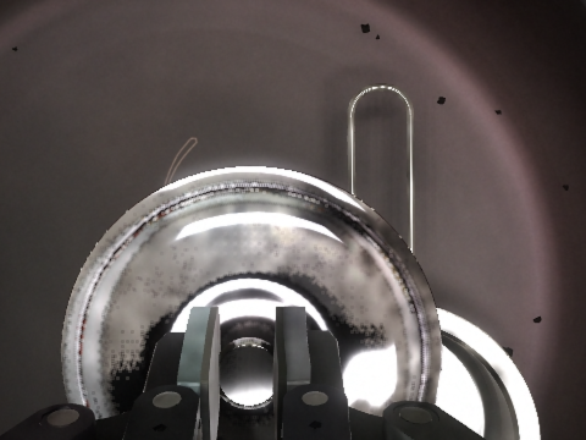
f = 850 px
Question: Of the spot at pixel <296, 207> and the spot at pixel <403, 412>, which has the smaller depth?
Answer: When the spot at pixel <296, 207> and the spot at pixel <403, 412> are compared by distance to the camera, the closer is the spot at pixel <403, 412>.

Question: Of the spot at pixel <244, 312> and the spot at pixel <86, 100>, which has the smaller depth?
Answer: When the spot at pixel <244, 312> and the spot at pixel <86, 100> are compared by distance to the camera, the closer is the spot at pixel <244, 312>.

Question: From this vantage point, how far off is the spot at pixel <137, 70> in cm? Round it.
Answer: The depth of the spot at pixel <137, 70> is 29 cm.

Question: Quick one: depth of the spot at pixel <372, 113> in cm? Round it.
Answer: The scene depth at the spot at pixel <372, 113> is 29 cm.

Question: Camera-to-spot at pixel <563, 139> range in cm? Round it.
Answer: The distance between the lens and the spot at pixel <563, 139> is 28 cm.

